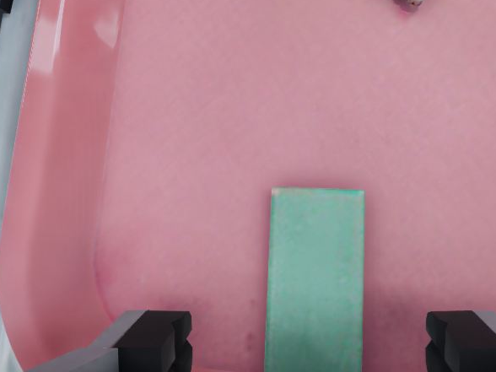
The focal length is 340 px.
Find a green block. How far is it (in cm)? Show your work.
Pixel: (318, 237)
Opposite edges: (267, 293), (363, 296)
Size in pixels = sqrt((363 - 267)**2 + (296 - 293)**2) = 96 px
Physical size ~ 2.9 cm
Depth = focal length * physical size / size in pixels = 340 * 2.9 / 96 = 10.3 cm
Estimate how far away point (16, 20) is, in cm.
12.2
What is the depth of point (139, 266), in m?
0.116
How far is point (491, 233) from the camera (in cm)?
11.3
